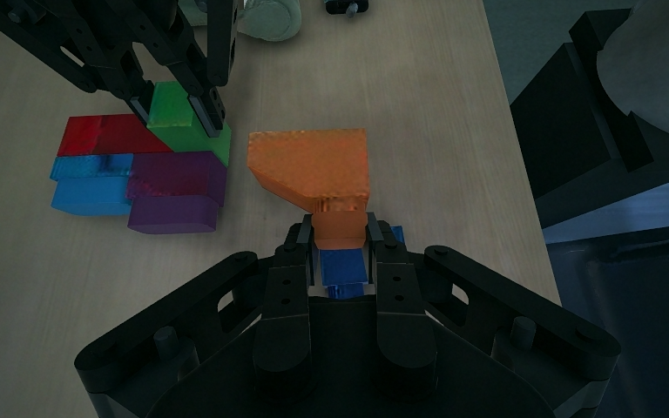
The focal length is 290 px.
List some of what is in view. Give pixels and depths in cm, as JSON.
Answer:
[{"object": "green toy block", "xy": [174, 104], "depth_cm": 19.9}, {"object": "blue toy block", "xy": [84, 179], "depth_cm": 22.1}, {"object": "orange toy block", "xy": [321, 162], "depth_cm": 14.4}, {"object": "purple toy block", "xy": [159, 202], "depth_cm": 21.2}]

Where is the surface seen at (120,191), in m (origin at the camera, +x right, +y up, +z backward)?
(-0.161, 0.013, -0.219)

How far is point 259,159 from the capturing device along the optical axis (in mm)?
145

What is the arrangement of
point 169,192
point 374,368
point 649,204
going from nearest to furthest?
point 374,368, point 169,192, point 649,204

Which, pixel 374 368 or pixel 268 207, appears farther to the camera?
pixel 268 207

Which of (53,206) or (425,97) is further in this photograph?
(425,97)

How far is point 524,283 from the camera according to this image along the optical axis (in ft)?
0.765

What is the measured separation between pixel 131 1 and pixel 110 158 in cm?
13.3

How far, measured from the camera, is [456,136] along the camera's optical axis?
0.906ft

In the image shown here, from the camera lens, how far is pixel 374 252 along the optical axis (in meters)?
0.122

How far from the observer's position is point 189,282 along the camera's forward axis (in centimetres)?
9.8

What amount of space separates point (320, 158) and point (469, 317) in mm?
94

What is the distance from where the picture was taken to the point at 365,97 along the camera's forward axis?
291 millimetres

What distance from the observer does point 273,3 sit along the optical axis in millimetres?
271

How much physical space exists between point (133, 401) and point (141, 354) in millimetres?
11

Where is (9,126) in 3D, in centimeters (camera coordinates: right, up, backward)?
(-32.2, 8.1, -28.7)

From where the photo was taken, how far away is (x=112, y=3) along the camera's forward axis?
0.136 metres

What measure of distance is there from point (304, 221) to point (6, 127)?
1.150ft
